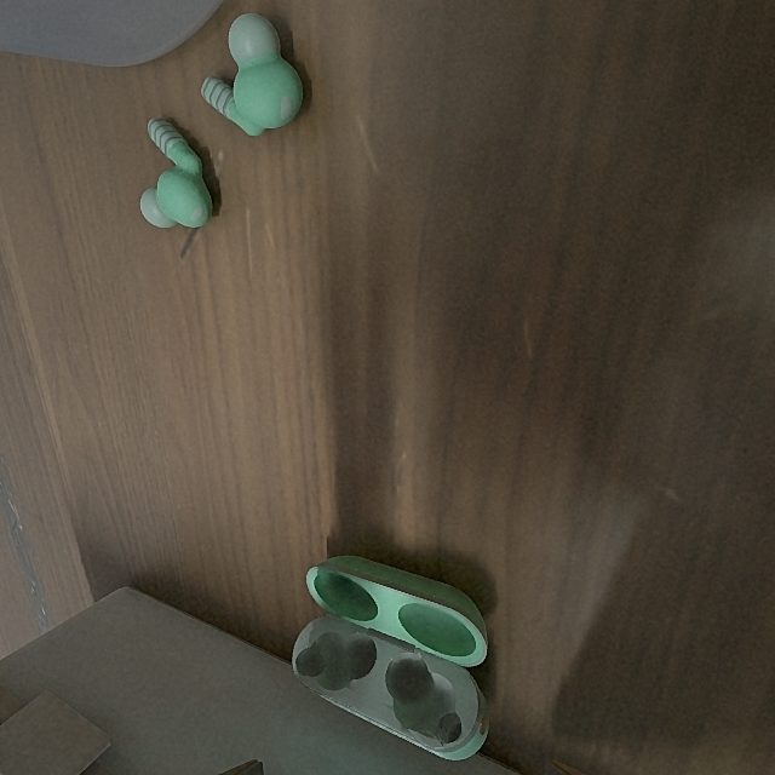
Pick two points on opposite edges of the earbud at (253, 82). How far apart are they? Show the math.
Actual size ≈ 2.3 cm
Endpoints: (227, 118), (279, 48)
Size in the image = √((279 − 227)² + (118 − 48)²) = 87 px
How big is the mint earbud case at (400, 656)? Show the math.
Actual size ≈ 5.5 cm
Endpoints: (305, 626), (474, 680)
Size in the image = √((474 − 305)² + (680 − 626)²) = 177 px
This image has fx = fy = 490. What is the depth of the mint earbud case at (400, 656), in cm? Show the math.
Depth = focal length × actual size ÷ size in the image = 490 × 5.5 ÷ 177 = 15.2 cm
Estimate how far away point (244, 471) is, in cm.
17.9
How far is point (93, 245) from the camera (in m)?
0.18
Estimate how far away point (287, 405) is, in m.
0.16
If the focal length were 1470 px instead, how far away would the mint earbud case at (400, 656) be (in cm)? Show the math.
Depth = focal length × actual size ÷ size in the image = 1470 × 5.5 ÷ 177 = 45.7 cm
